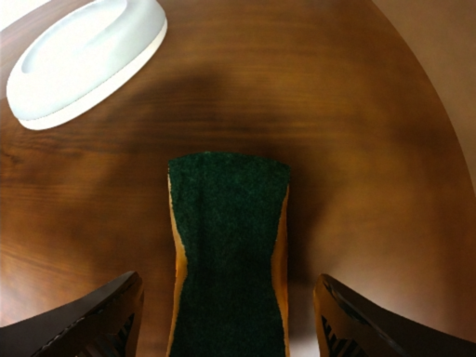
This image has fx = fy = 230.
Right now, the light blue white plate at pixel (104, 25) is 20.6 centimetres from the gripper tips.
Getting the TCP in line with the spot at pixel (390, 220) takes 9.3 centimetres to the right and 1.0 centimetres up.
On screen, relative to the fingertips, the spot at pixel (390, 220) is higher.
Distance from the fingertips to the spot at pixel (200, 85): 12.5 centimetres.
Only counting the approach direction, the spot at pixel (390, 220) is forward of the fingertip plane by 3.1 centimetres.
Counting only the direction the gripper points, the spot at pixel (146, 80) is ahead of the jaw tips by 9.7 centimetres.
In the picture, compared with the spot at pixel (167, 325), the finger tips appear higher.
